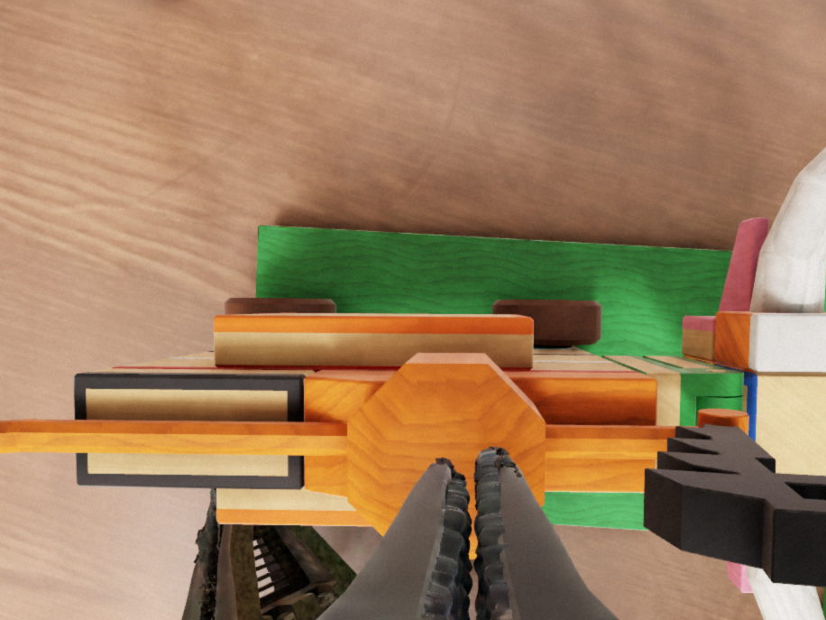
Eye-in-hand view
Along the line the hand is pointing, how far ahead of the fingertips does the flat rectangular block near column 243, row 347 lie?
Answer: 0.080 m.
What lateral offset do the fingertips have to make up to be aligned with the flat rectangular block near column 243, row 347?
Answer: Left 0.069 m.
Which direction, left or right, aligns the end effector with the point at column 50, row 487?
Answer: Left.
How far are you from the point at column 210, row 456? Measure from the fingertips.
Answer: 0.098 m.
find the forward offset of the point at column 50, row 487 from the fingertips along the gripper's axis
Answer: 0.176 m.
Figure out whether the point at column 661, row 467 lies left or right of the hand.
Answer: Right.
Guess how far the point at column 661, row 467 is from the lens.
Answer: 0.120 m.
